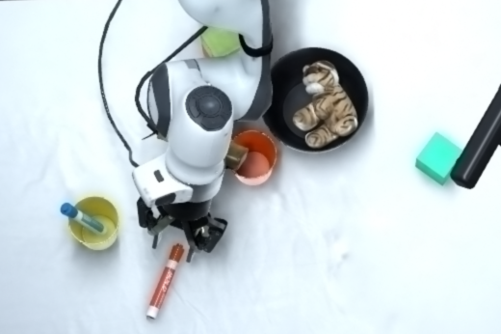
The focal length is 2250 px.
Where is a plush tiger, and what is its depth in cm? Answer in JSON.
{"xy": [331, 100], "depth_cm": 348.3}
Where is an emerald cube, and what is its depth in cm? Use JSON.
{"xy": [437, 155], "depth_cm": 347.9}
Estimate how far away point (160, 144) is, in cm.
353.6
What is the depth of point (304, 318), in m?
3.455
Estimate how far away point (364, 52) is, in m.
3.585
